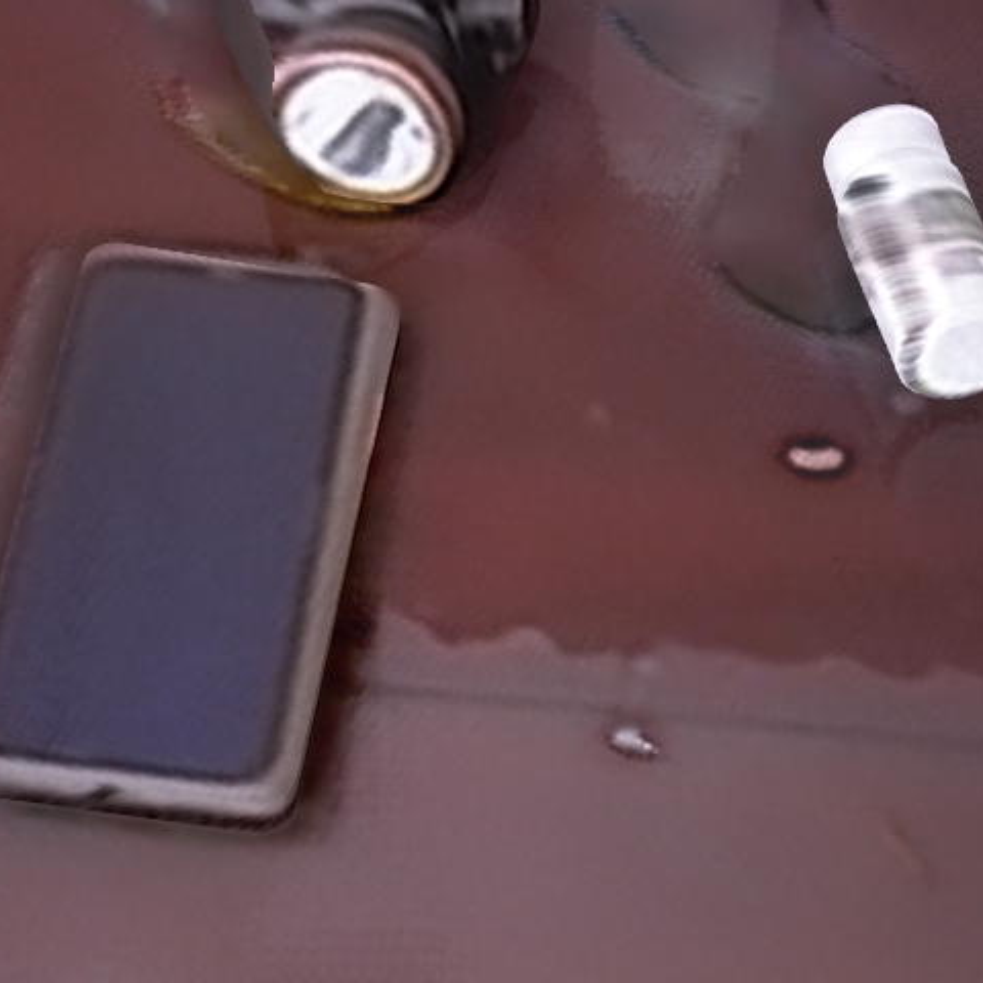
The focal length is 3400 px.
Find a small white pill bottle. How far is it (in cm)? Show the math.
Location: (934, 349)
Edge pixels: (881, 155), (981, 391)
Size in pixels = sqrt((981 - 881)^2 + (391 - 155)^2) = 256 px
Real size: about 5.8 cm
Depth = focal length * real size / size in pixels = 3400 * 5.8 / 256 = 77.0 cm
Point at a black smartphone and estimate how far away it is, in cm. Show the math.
Location: (207, 678)
Edge pixels: (18, 504), (345, 577)
Size in pixels = sqrt((345 - 18)^2 + (577 - 504)^2) = 335 px
Real size: about 7.3 cm
Depth = focal length * real size / size in pixels = 3400 * 7.3 / 335 = 74.1 cm
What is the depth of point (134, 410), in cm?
74.8
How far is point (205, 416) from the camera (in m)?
0.747
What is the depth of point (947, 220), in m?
0.750
